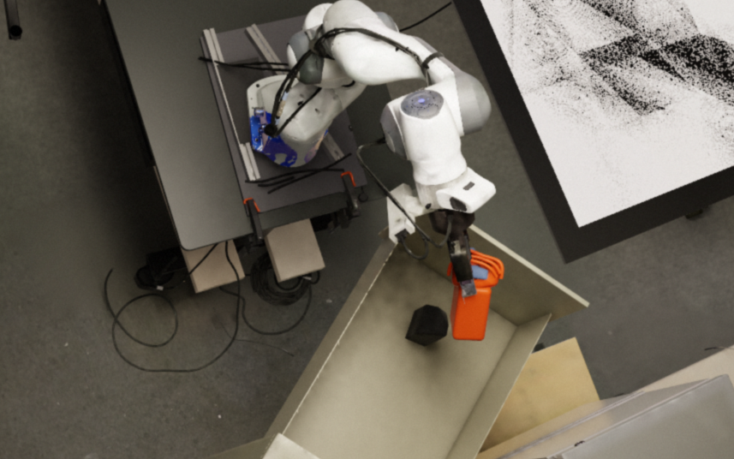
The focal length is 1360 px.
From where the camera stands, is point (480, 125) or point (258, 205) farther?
point (258, 205)

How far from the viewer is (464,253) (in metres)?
2.187

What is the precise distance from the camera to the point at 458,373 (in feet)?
8.608

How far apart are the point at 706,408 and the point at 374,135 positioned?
45.42 inches

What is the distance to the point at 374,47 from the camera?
7.672ft

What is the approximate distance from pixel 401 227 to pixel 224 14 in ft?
4.209

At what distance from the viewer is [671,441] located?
8.086 feet

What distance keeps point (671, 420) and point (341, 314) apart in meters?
0.638

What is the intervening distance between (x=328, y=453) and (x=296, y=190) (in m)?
0.854

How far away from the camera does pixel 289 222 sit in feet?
10.481

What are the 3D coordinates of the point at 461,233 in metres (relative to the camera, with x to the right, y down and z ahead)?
(0.153, 0.006, 2.207)

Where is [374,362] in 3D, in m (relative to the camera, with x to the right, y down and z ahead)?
(0.015, 0.252, 2.583)

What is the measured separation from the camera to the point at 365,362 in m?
2.578

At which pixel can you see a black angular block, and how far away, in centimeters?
[422,330], 253.2 centimeters

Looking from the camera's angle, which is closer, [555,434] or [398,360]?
[398,360]

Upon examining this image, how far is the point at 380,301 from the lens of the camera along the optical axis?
2613 millimetres

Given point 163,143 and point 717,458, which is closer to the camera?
point 717,458

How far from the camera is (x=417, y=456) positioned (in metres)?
2.565
